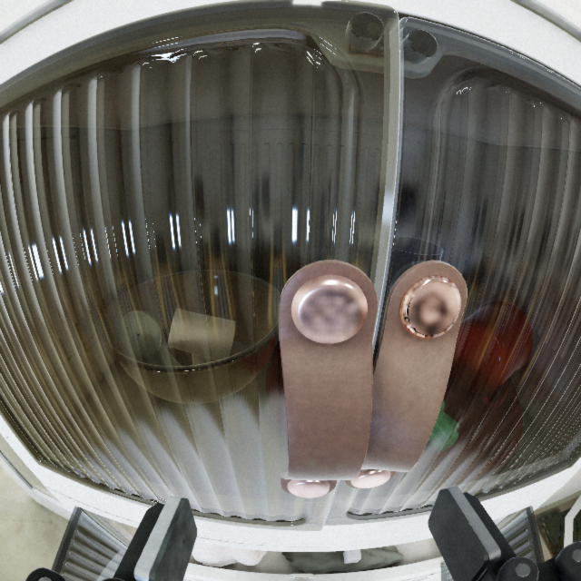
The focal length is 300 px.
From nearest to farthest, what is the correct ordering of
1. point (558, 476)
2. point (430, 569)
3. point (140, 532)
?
point (140, 532), point (558, 476), point (430, 569)

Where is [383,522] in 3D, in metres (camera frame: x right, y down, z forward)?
(0.052, 0.130, 0.125)

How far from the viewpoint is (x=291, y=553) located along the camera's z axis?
297 millimetres

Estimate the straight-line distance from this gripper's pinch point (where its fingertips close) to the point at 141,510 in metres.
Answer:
0.127

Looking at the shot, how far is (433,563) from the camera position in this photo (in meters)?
0.246

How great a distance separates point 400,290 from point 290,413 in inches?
1.45

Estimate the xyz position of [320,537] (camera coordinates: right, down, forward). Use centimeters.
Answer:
(1.8, 15.0, 13.5)

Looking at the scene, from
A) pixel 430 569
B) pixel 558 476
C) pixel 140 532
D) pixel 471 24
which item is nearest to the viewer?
pixel 471 24

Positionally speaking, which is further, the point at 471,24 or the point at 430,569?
the point at 430,569

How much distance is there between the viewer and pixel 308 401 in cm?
6.2

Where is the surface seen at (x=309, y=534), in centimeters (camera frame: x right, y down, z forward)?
(1.1, 14.3, 13.2)

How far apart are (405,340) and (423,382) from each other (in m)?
0.012

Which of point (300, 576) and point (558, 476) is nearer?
point (558, 476)

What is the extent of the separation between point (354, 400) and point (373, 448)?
0.064 ft

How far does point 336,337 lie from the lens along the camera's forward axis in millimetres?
61

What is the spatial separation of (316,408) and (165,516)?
2.45 inches

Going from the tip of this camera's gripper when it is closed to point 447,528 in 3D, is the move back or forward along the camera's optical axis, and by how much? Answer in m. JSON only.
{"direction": "back", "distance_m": 0.026}

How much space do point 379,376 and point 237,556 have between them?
0.378 m

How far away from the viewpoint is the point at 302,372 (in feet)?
0.207

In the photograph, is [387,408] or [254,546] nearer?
[387,408]

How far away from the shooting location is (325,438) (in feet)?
0.204

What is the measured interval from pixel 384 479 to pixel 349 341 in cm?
7.1

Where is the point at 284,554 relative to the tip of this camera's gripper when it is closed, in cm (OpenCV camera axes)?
(-1.7, 28.9, 20.5)

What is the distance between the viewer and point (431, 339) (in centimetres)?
6.6

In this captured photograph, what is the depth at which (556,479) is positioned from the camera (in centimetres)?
12.8

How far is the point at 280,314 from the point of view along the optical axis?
62 millimetres

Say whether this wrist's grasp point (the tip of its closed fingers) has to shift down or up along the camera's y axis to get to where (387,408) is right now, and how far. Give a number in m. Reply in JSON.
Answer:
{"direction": "up", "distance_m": 0.049}
